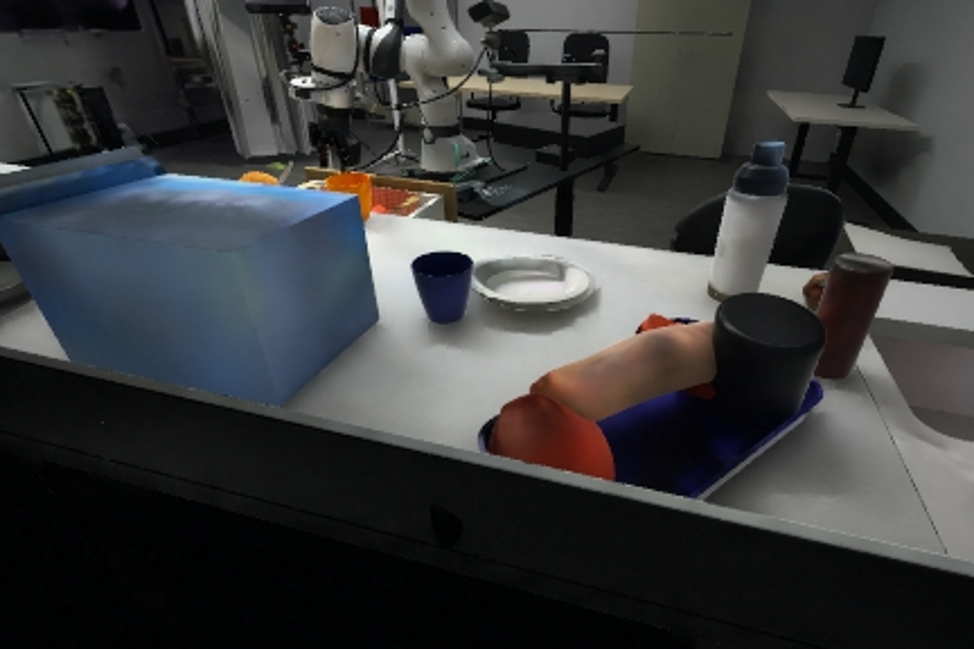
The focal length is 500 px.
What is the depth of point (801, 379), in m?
0.467
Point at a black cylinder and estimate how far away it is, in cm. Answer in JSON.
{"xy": [769, 352], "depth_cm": 44.8}
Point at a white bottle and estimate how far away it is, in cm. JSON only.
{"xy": [742, 273], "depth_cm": 70.9}
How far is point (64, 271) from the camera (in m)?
0.490
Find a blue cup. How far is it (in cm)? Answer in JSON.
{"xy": [440, 271], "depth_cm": 68.8}
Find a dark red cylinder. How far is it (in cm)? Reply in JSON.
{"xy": [848, 303], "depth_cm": 53.8}
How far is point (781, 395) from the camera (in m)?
0.472
